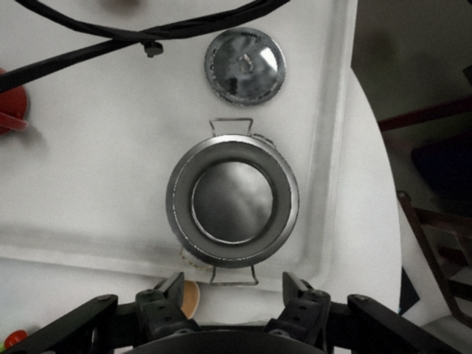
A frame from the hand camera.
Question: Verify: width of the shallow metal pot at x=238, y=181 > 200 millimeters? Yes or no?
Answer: no

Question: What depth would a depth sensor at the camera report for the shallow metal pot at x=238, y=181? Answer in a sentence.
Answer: The depth at the shallow metal pot at x=238, y=181 is 206 millimeters.

